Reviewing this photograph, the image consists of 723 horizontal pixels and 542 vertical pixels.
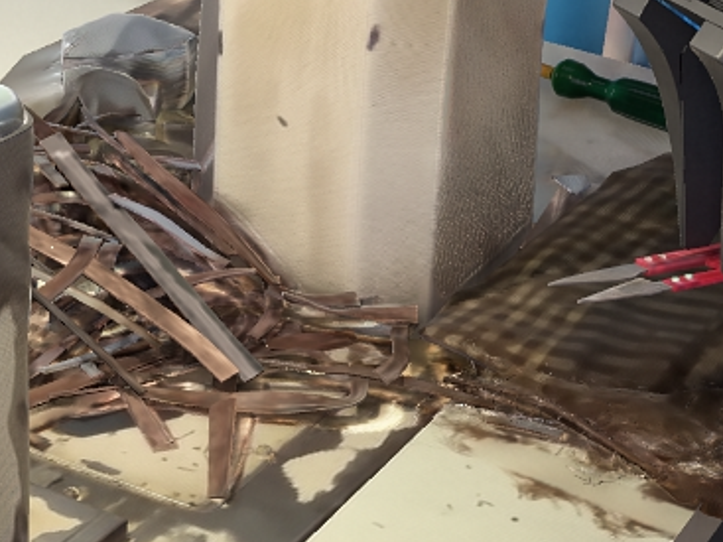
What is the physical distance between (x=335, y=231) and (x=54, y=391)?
5.69 inches

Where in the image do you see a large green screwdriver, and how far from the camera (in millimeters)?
(566, 75), 1239 millimeters

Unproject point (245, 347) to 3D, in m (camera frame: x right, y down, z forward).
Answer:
(-0.049, 0.033, 0.970)

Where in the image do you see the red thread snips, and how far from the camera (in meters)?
[676, 282], 0.928 meters

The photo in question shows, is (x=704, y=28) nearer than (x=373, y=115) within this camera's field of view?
Yes

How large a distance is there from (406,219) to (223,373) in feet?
0.366

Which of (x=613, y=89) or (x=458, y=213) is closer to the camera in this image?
(x=458, y=213)

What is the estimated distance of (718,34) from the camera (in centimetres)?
86.2

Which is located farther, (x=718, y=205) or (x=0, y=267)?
(x=718, y=205)

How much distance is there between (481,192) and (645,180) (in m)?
0.138

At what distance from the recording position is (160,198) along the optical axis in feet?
3.323

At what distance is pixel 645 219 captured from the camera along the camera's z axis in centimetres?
109.1

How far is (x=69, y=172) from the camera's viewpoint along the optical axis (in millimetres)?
1007

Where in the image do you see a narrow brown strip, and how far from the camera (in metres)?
(219, 369), 0.933 metres

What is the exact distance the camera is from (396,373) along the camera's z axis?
0.943 m

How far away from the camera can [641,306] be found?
1016 millimetres

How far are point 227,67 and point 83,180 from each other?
0.083 metres

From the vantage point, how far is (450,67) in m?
0.965

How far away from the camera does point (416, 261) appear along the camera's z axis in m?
0.993

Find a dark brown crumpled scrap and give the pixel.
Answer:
(680, 446)

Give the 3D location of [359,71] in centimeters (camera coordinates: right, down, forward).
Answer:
(-0.1, -8.3, 95.2)
